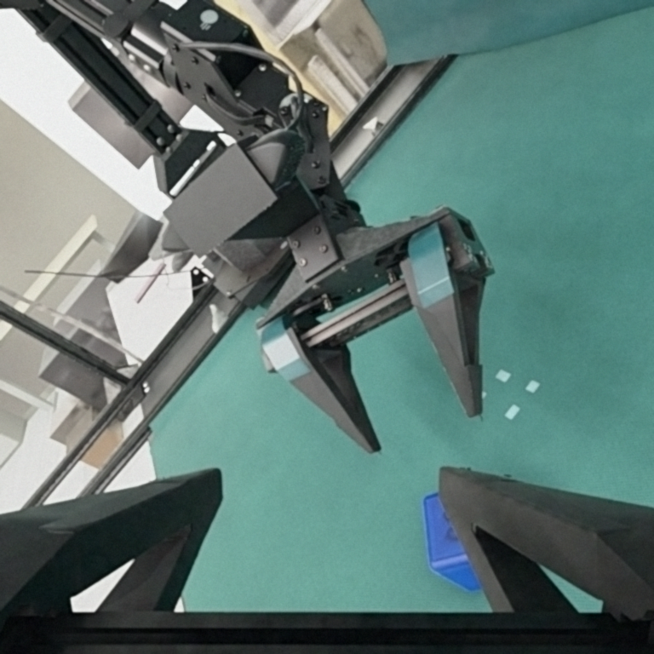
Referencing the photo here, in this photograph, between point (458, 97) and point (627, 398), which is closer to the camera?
point (627, 398)

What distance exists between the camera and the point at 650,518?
0.09 m

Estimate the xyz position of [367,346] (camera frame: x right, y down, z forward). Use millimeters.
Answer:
(38, 18, 459)

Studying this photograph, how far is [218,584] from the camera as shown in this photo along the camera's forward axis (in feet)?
1.34

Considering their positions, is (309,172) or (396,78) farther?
(396,78)

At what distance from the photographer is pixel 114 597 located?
11.5 centimetres

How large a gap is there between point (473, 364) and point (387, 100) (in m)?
0.67

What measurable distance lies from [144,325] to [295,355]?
128.4 centimetres

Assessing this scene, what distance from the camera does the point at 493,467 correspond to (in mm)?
301

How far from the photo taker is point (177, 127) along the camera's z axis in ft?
1.94

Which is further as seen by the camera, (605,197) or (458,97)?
(458,97)

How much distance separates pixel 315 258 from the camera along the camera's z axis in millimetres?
284

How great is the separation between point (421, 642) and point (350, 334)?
0.848 ft

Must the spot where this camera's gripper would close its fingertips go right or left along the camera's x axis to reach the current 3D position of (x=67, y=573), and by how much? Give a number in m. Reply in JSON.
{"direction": "left", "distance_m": 0.042}

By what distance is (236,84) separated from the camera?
0.34m

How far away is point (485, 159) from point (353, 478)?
34.6 centimetres

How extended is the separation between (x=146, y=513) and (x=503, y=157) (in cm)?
48.4

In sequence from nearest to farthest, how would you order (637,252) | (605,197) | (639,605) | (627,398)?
(639,605), (627,398), (637,252), (605,197)

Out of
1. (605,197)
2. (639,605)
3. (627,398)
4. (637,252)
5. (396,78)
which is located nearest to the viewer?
(639,605)

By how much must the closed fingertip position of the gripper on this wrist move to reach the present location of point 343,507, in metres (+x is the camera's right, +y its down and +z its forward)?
(0.011, 0.083, 0.209)

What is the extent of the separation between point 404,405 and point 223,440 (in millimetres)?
240

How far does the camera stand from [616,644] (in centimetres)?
7.4

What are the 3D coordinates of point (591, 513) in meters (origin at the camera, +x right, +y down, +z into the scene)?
(0.049, 0.034, 0.090)

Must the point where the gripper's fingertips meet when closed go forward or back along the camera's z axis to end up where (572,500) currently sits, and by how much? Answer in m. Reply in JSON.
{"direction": "back", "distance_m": 0.054}

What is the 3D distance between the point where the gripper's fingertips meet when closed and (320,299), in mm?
173

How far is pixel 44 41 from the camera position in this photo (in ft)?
1.57

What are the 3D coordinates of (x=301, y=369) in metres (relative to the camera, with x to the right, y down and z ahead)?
(-0.016, 0.026, 0.304)
